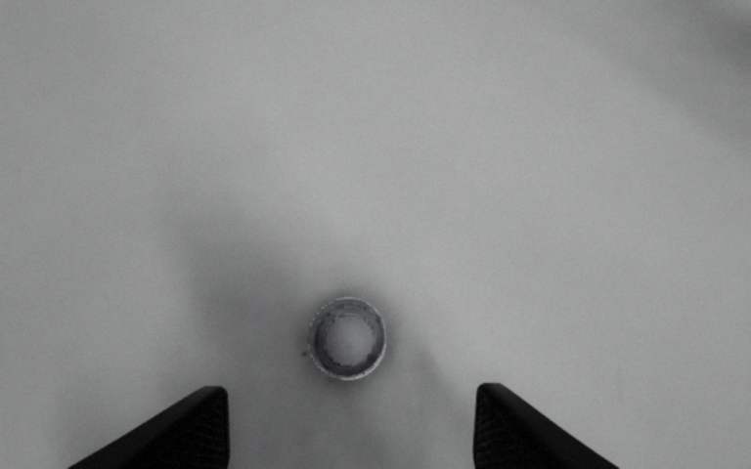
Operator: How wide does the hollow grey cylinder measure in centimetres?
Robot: 3.0 cm
